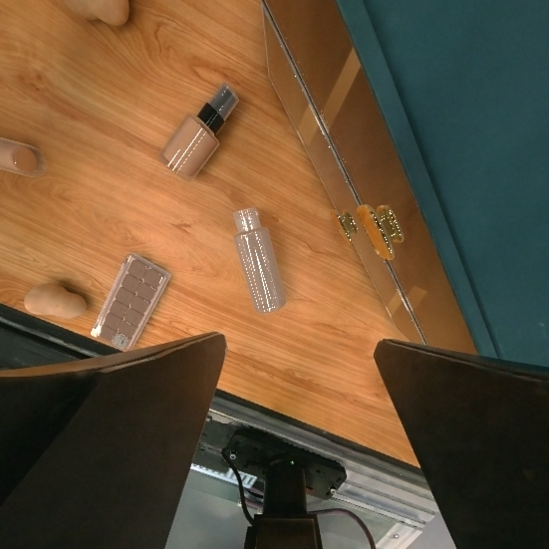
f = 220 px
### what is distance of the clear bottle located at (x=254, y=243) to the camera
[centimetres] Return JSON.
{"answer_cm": 23.0}

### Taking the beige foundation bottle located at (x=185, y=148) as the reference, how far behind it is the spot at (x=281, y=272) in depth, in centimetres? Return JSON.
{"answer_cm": 6.3}

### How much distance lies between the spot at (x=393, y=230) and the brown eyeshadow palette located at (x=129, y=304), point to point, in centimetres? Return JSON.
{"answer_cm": 30.7}

